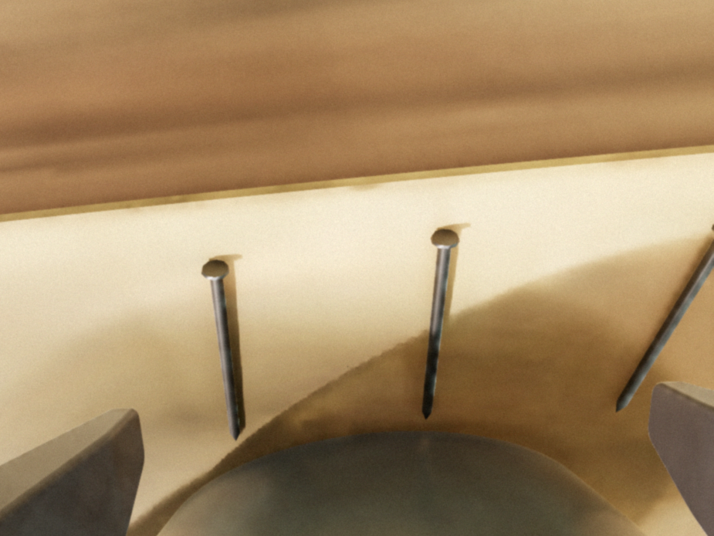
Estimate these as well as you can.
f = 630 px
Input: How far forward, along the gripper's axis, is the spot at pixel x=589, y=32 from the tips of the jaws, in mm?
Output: 104
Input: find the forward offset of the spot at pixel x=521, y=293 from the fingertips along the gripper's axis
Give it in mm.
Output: 59
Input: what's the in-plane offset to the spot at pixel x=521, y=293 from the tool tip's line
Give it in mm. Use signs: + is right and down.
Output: +40, -5
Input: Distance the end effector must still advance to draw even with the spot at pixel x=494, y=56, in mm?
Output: 98
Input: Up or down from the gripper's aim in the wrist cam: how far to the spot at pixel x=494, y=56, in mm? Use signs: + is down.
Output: -65
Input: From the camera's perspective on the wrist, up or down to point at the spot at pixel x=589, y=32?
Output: up
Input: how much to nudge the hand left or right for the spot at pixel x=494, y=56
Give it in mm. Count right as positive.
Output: +38
